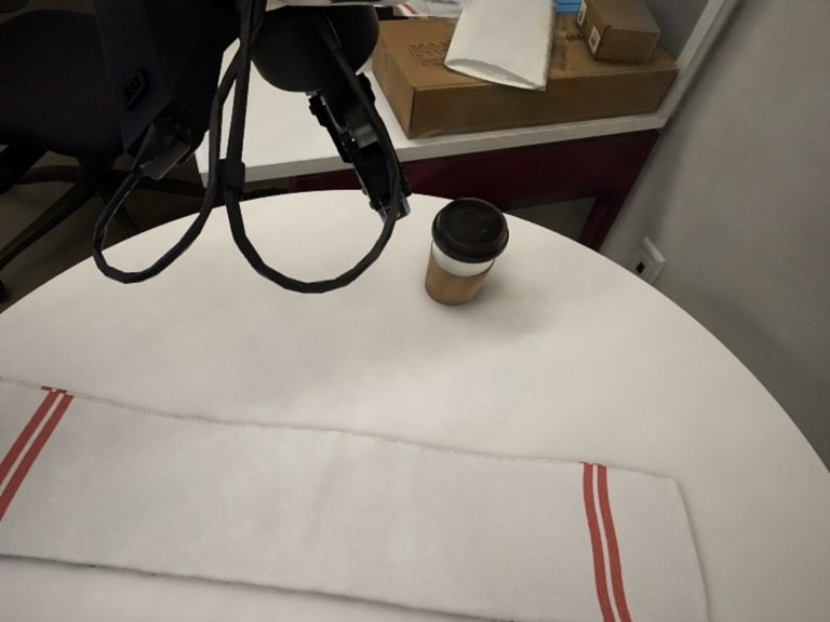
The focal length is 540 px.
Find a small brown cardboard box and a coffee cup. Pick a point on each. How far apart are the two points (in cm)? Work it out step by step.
Small brown cardboard box: at (628, 19), depth ≈ 80.5 cm
Coffee cup: at (453, 281), depth ≈ 57.8 cm
Gap across the image ≈ 48.6 cm
Depth gap = 80.5 - 57.8 = 22.7 cm
Distance = √(gap across the image² + depth gap²) = √(48.6² + 22.7²) = 53.6 cm
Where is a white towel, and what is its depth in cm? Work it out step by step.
Location: (183, 523)
Edges: (341, 596), (362, 435)
Size in pixels = √((362 - 341)² + (596 - 435)²) = 162 px
Real size ≈ 13.5 cm
Depth = focal length × real size / size in pixels = 540 × 13.5 / 162 = 45.0 cm
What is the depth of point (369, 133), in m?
0.292
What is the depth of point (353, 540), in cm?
45.0
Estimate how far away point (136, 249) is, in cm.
60.9
